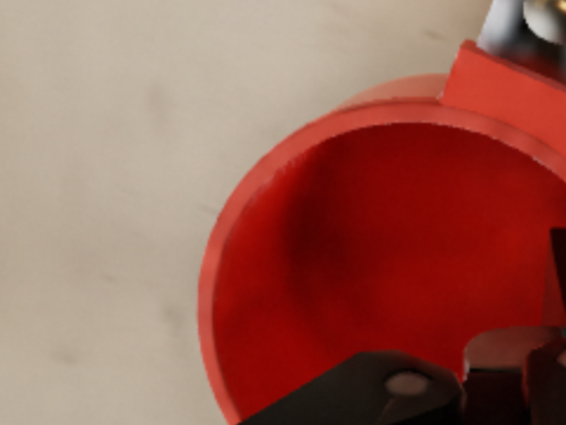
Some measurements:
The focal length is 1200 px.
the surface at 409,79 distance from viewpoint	7 inches
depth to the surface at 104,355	9 inches
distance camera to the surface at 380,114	6 inches
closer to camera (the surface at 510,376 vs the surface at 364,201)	the surface at 510,376
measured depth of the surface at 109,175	8 inches
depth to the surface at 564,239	6 inches
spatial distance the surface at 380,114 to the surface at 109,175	3 inches
